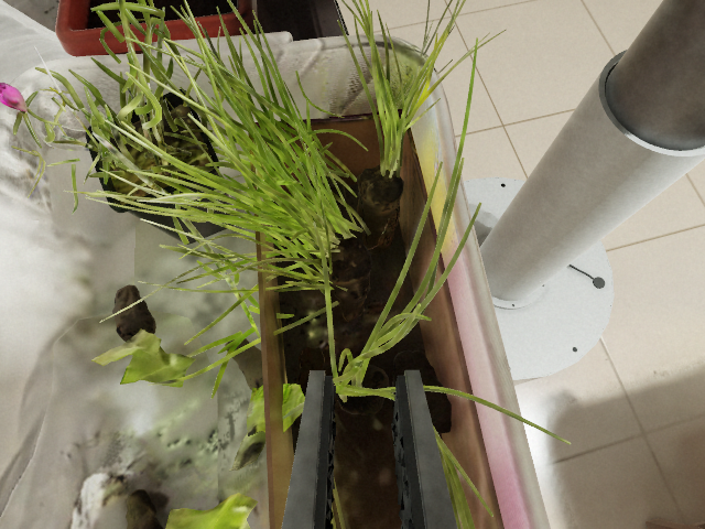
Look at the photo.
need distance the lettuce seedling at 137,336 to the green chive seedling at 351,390 approx. 13.9 cm
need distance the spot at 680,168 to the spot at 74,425 approx. 63.8 cm
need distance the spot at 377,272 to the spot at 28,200 approx. 22.0 cm
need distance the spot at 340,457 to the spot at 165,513 approx. 10.5 cm
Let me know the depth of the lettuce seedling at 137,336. approx. 27.2 cm
